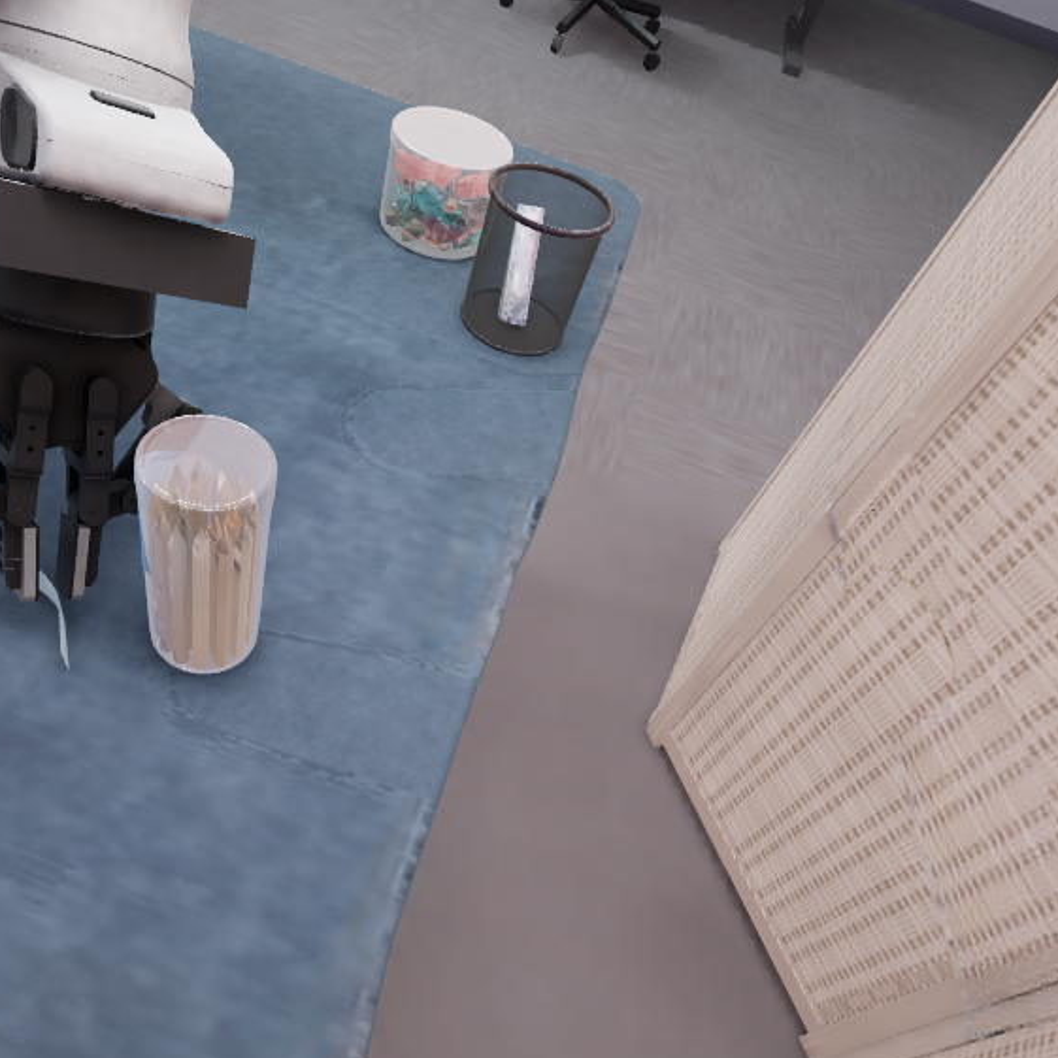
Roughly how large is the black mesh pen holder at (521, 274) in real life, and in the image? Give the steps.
Physical size ≈ 12.9 cm
Opposite edges: (501, 350), (561, 169)
Size in pixels = √((561 - 501)² + (350 - 169)²) = 191 px
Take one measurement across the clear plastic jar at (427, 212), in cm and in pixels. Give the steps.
Physical size ≈ 6.1 cm
Opposite edges: (412, 250), (442, 177)
Size in pixels = √((442 - 412)² + (250 - 177)²) = 79 px
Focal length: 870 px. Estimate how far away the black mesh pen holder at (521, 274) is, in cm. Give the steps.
Depth = focal length · physical size / size in pixels = 870 · 12.9 / 191 = 58.8 cm
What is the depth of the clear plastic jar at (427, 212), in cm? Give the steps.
Depth = focal length · physical size / size in pixels = 870 · 6.1 / 79 = 67.2 cm
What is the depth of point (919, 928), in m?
0.95
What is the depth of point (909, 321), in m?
1.11
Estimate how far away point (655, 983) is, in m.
1.16
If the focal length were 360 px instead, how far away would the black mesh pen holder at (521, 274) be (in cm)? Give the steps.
Depth = focal length · physical size / size in pixels = 360 · 12.9 / 191 = 24.3 cm
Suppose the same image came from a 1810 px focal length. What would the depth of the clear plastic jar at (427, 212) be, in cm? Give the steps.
Depth = focal length · physical size / size in pixels = 1810 · 6.1 / 79 = 139.8 cm
